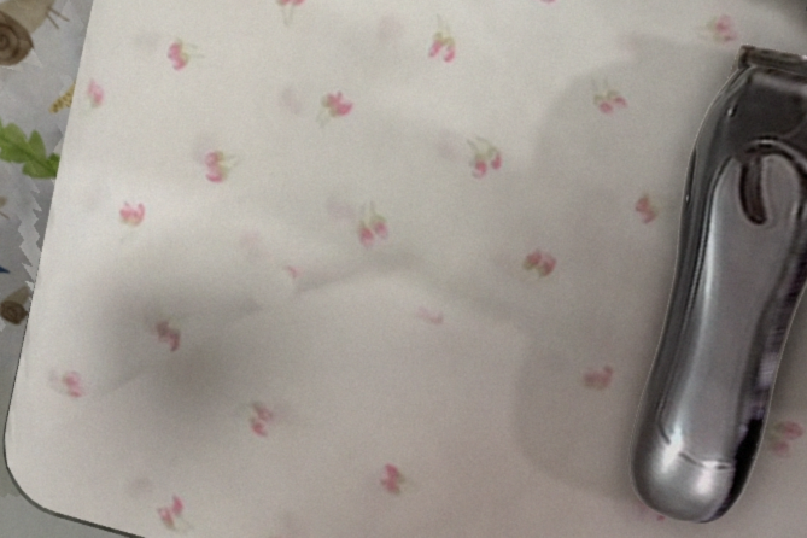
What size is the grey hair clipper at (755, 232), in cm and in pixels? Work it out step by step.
Physical size ≈ 13.2 cm
Edge pixels: (695, 523), (792, 53)
Apparent size = √((792 - 695)² + (523 - 53)²) = 480 px
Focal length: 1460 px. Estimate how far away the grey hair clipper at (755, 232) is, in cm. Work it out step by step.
Depth = focal length · physical size / apparent size = 1460 · 13.2 / 480 = 40.1 cm
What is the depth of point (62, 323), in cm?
46.8
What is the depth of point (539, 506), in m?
0.43
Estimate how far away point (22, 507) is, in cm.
100.8
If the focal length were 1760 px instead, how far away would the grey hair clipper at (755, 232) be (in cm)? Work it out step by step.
Depth = focal length · physical size / apparent size = 1760 · 13.2 / 480 = 48.4 cm
